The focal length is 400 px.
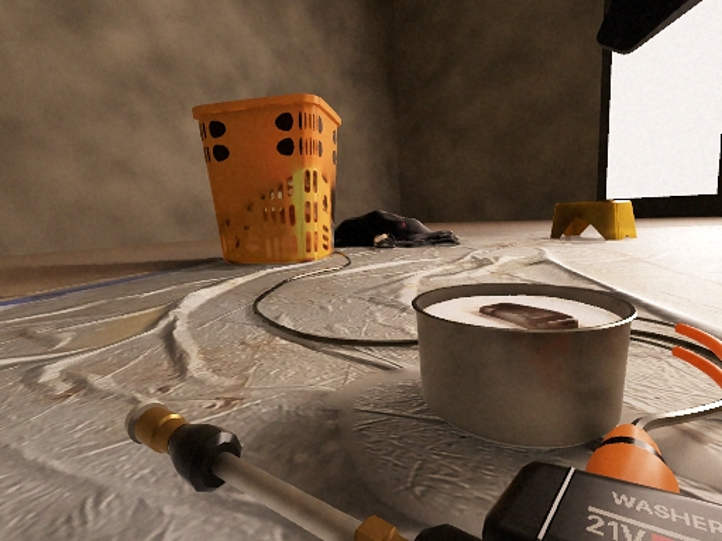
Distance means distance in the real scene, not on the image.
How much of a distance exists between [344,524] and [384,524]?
0.041 feet

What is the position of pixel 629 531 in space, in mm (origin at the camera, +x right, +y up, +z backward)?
(59, -57, -88)

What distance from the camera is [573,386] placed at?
194mm

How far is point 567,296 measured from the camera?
0.924 feet

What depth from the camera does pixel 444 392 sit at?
0.224 meters

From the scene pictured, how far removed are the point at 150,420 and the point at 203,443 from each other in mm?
44

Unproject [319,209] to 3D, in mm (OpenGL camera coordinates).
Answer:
(-114, 168, -1089)

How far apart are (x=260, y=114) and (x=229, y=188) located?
0.209 meters

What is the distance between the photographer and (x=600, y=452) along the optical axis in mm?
140

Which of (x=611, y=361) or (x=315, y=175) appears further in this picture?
(x=315, y=175)

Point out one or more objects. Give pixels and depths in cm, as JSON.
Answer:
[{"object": "orange plastic basket", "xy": [244, 148], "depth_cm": 103.8}, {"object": "hose", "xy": [332, 340], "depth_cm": 38.5}, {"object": "dark brown rectangle", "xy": [515, 316], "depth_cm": 22.6}, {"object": "yellow stool", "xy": [612, 221], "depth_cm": 129.6}, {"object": "metal pot", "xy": [494, 359], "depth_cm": 19.9}]

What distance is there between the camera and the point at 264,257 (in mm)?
1091

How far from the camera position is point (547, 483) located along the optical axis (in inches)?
4.08

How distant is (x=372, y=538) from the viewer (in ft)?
0.367

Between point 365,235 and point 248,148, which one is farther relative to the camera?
point 365,235

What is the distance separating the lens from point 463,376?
21.2 cm

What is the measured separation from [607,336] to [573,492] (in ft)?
0.385

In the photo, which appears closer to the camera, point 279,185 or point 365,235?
point 279,185
